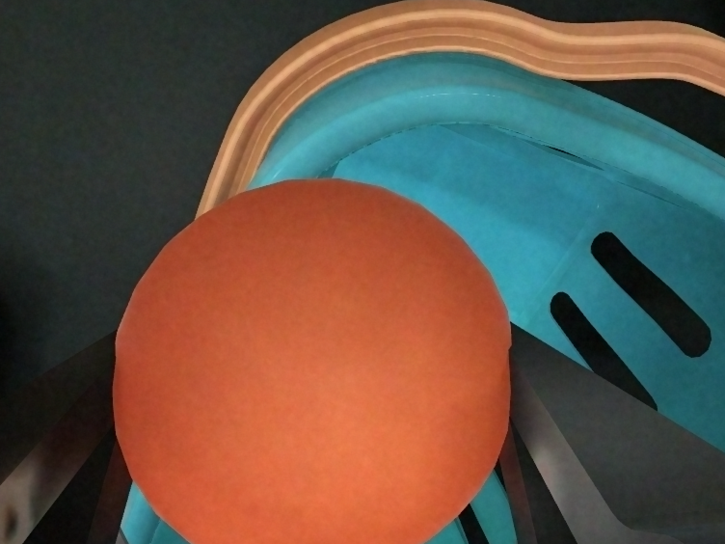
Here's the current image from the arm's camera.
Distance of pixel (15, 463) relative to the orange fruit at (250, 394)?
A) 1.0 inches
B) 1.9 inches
A
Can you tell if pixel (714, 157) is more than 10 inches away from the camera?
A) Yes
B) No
B
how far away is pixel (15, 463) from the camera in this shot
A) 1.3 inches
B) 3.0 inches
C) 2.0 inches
B
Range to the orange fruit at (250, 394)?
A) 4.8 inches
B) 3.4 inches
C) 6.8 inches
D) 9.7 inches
B
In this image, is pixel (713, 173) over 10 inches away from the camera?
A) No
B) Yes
A
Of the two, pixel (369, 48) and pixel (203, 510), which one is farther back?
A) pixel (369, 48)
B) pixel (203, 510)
A
